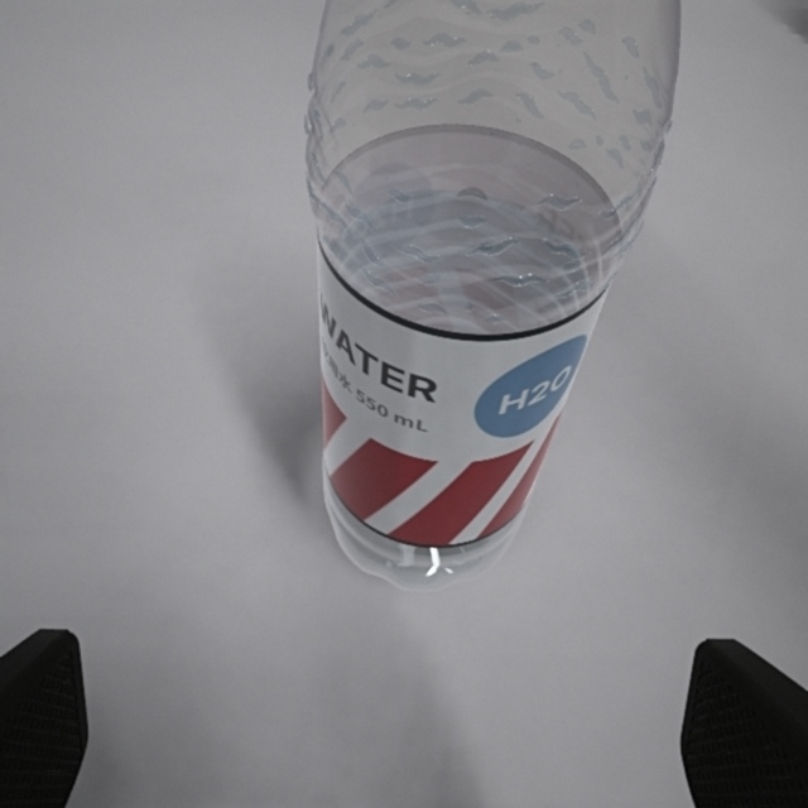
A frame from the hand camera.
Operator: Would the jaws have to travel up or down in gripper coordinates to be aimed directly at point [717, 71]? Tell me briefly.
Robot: It's up in the gripper's frame.
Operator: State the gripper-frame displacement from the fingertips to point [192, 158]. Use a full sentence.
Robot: Move the gripper 9.0 centimeters left, 6.7 centimeters up and 28.7 centimeters forward.
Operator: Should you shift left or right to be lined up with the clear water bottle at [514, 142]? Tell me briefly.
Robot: The clear water bottle? right.
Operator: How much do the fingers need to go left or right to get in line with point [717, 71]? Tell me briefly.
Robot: 17.9 centimeters right, more or less.
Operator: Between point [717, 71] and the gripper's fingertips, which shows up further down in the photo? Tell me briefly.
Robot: In the photo, the gripper's fingertips appear further down.
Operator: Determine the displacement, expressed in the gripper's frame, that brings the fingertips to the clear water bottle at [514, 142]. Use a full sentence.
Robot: It's 1.9 centimeters right, 7.7 centimeters up and 2.1 centimeters forward in the gripper's frame.
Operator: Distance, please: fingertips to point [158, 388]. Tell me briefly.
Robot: It measures 19.9 centimeters.
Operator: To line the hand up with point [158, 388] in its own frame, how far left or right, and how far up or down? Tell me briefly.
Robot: Move the gripper 8.4 centimeters left and 1.0 centimeters down.
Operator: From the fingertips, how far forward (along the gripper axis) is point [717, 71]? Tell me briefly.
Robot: It's 37.1 centimeters.
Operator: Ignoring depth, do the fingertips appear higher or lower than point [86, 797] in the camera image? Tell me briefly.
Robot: The fingertips are higher in the camera image.
